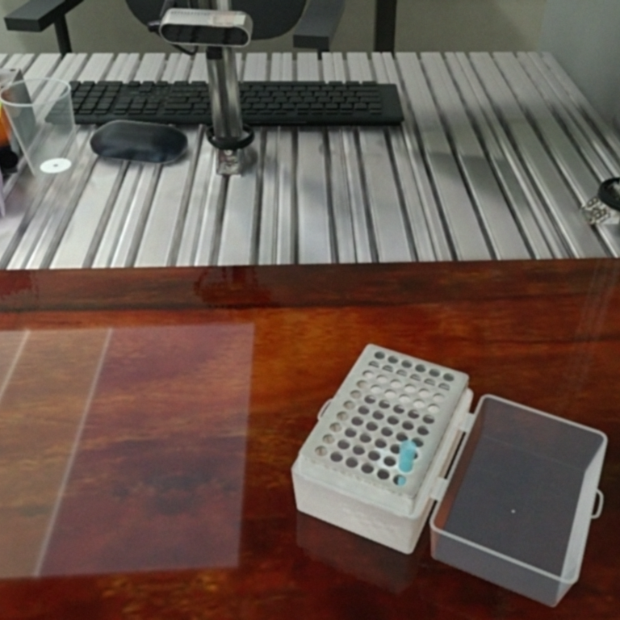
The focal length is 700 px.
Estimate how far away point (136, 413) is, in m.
0.531
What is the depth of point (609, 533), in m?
0.460
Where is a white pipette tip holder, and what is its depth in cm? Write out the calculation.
Position in the image: (525, 507)
Opposite edges: (318, 416), (589, 525)
Span in the image = √((589 − 318)² + (525 − 416)²) = 292 px
Physical span ≈ 18.5 cm
Depth = focal length × physical span / span in the image = 700 × 18.5 / 292 = 44.3 cm
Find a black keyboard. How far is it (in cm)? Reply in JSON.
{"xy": [362, 106], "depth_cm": 91.6}
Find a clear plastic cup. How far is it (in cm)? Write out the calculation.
Position in the image: (57, 154)
Opposite edges: (32, 78), (45, 179)
Span in the image = √((45 − 32)² + (179 − 78)²) = 102 px
Physical span ≈ 11.2 cm
Depth = focal length × physical span / span in the image = 700 × 11.2 / 102 = 76.9 cm
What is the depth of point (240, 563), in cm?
43.8
